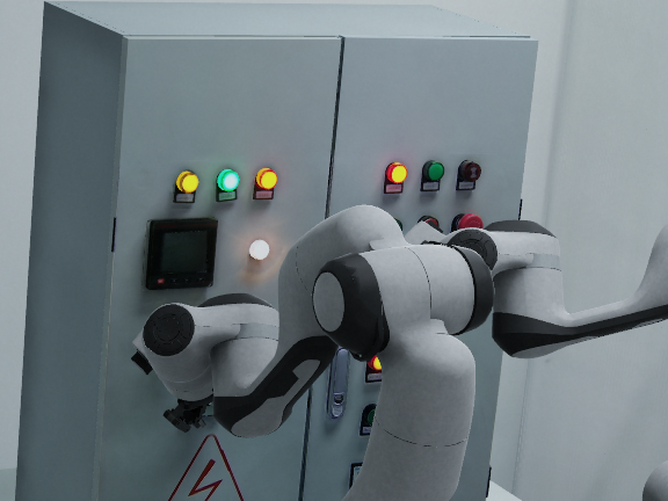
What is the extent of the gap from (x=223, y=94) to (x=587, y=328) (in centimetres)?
59.1

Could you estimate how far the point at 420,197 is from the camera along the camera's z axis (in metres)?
3.172

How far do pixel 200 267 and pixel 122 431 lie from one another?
25.8 centimetres

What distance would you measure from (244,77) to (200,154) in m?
0.123

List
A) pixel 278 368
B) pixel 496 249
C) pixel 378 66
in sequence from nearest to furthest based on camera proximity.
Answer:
pixel 278 368
pixel 496 249
pixel 378 66

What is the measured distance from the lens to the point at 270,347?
9.066 feet

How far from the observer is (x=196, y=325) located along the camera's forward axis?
2.738m

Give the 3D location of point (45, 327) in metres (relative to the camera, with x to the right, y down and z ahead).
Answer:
(-0.425, 0.114, 3.170)

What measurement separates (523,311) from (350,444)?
0.466m

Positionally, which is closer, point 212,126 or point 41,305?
point 212,126

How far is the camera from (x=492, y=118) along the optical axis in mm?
3199

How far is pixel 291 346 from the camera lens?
2618mm

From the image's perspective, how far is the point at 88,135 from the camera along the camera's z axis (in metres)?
3.001

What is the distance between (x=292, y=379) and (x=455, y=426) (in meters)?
0.315

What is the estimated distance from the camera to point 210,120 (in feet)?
9.725

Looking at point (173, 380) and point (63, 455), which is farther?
point (63, 455)

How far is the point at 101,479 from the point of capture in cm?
302.9

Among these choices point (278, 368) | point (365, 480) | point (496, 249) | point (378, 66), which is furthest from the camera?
point (378, 66)

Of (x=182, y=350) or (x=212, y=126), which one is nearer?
(x=182, y=350)

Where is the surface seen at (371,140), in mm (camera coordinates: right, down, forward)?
(54, -158, 3104)

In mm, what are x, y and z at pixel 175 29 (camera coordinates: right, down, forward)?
(-219, -305, 2972)

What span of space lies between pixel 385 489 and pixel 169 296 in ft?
2.194

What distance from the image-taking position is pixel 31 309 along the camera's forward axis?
3214mm
